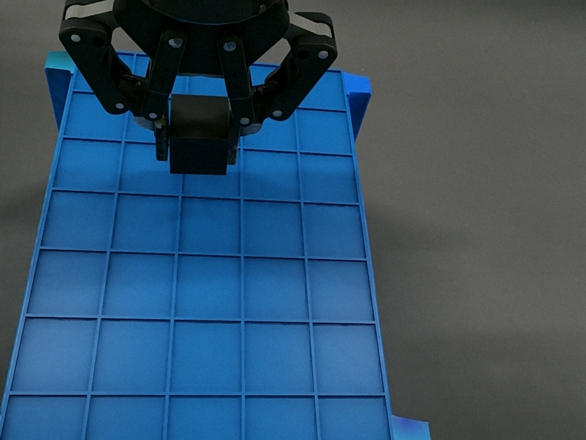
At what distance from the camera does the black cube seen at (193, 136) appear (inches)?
14.5 in from the camera.

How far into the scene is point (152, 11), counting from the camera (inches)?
Approximately 11.5 in.

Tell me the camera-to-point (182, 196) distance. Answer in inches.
It's roughly 16.4 in from the lens.

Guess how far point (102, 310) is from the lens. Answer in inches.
14.3 in or so.

